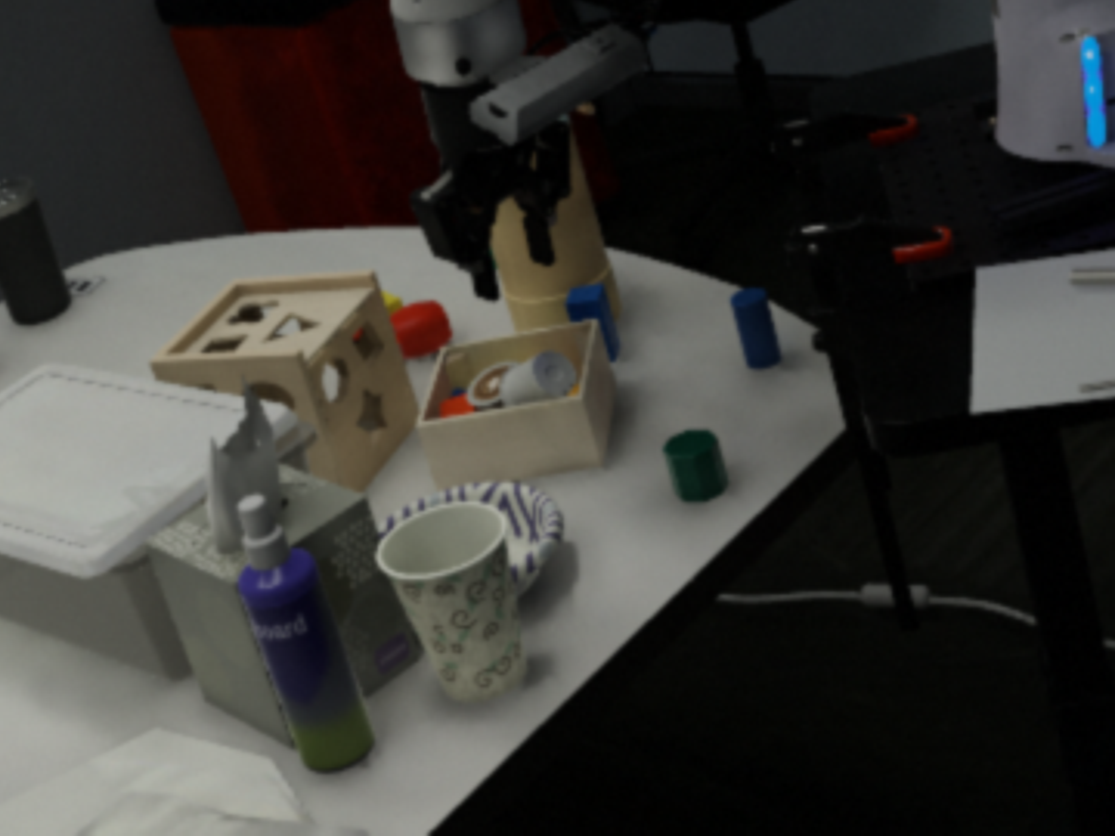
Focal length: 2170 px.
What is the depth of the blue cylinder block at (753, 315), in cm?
174.1
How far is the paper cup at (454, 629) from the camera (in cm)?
140.6
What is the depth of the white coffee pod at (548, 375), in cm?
172.5
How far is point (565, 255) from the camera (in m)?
1.811
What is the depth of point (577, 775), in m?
2.536
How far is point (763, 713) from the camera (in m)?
2.542
